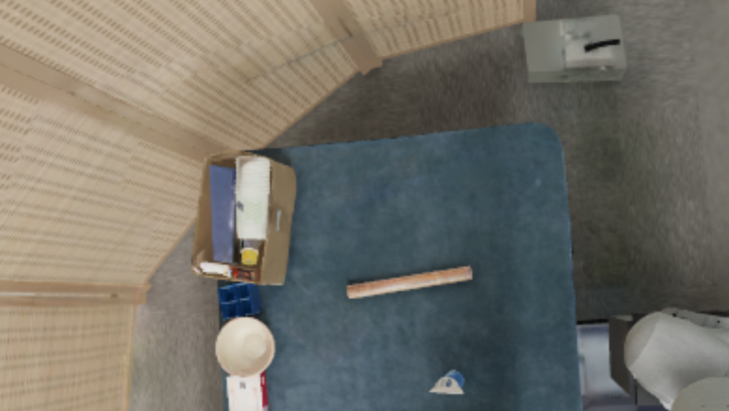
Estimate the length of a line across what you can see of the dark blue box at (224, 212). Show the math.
Real size ~ 17.7 cm
Edges: (223, 167), (227, 262)
Size in pixels = sqrt((227 - 223)**2 + (262 - 167)**2) = 95 px
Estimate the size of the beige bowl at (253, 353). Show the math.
Real size ~ 11.7 cm
Edges: (245, 317), (245, 377)
Size in pixels = 377 - 317 = 60 px
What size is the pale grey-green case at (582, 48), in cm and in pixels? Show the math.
Real size ~ 27.2 cm
Edges: (523, 51), (623, 47)
Size in pixels = sqrt((623 - 523)**2 + (51 - 47)**2) = 100 px
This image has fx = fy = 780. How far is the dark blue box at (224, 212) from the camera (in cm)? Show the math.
Distance = focal length * real size / size in pixels = 780 * 17.7 / 95 = 145.3 cm
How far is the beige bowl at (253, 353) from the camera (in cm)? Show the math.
Distance = focal length * real size / size in pixels = 780 * 11.7 / 60 = 152.1 cm
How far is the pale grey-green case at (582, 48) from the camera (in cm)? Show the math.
Distance = focal length * real size / size in pixels = 780 * 27.2 / 100 = 212.2 cm
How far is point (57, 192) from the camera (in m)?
1.666
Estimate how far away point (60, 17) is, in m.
1.281
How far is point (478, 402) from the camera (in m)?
1.492
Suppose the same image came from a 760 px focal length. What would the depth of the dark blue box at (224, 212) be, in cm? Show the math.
Distance = focal length * real size / size in pixels = 760 * 17.7 / 95 = 141.6 cm
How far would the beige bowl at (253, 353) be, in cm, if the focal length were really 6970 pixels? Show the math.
Distance = focal length * real size / size in pixels = 6970 * 11.7 / 60 = 1359.2 cm
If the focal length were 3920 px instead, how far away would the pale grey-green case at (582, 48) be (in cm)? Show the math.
Distance = focal length * real size / size in pixels = 3920 * 27.2 / 100 = 1066.2 cm
